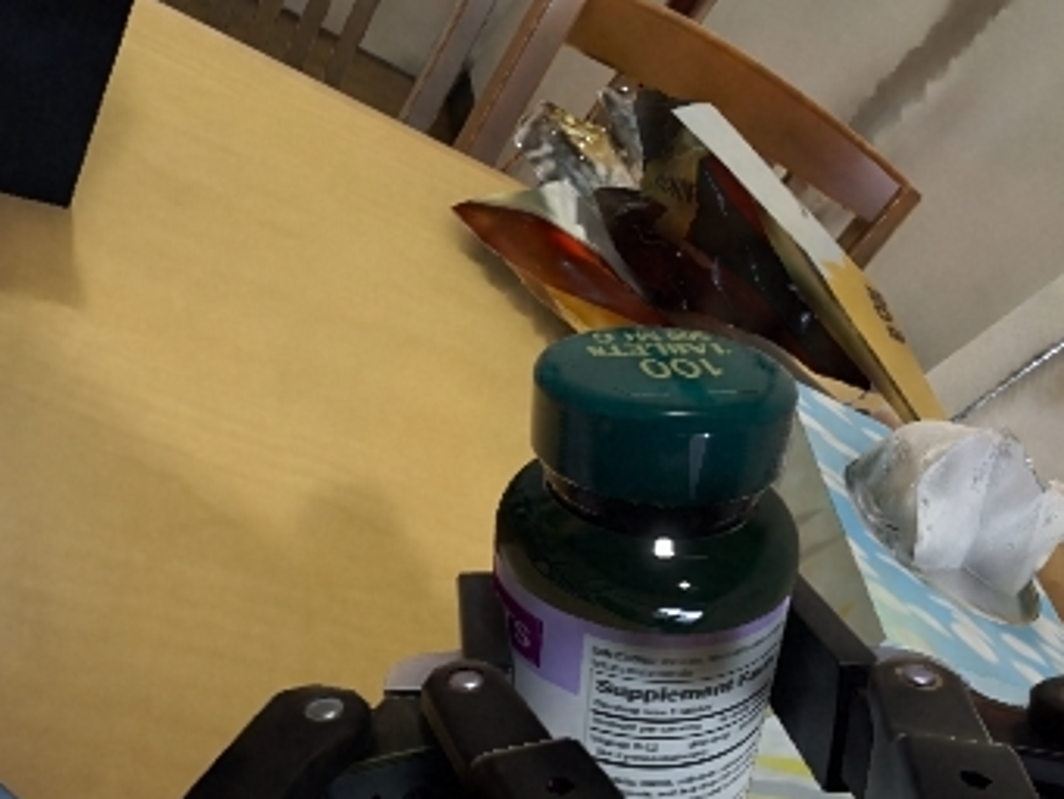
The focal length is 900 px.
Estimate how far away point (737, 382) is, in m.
0.131
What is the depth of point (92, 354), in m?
0.340
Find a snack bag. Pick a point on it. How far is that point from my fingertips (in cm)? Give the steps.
Where the fingertips would meet: at (624, 614), depth ~ 16.9 cm
Snack bag: at (778, 282), depth ~ 51.4 cm
Ahead = object depth - fingertip depth = 51.4 - 16.9 = 34.5 cm
Right of the fingertips ~ 15.1 cm
Down from the fingertips ~ -12.8 cm
Total distance = sqrt(ahead**2 + right**2 + down**2) = sqrt(34.5**2 + 15.1**2 + (-12.8)**2) = 39.8 cm
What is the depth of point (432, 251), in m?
0.525
